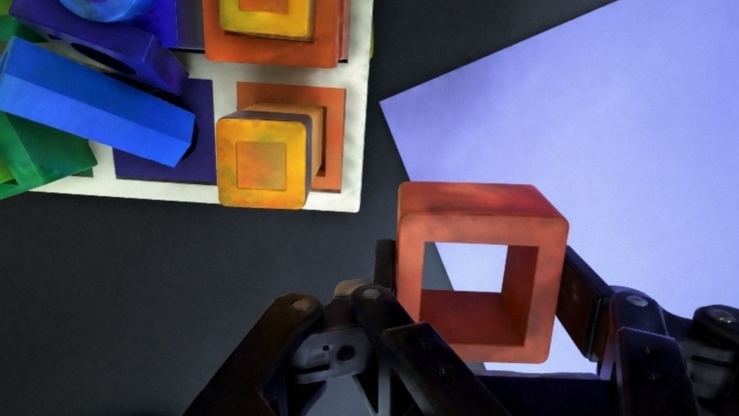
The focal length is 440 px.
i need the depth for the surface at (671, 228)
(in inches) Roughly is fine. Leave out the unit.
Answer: 10
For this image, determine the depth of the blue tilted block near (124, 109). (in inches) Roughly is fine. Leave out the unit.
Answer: 8
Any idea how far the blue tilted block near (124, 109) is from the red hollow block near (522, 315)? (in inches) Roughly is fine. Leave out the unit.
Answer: 7
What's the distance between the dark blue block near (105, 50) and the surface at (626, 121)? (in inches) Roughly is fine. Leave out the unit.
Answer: 10
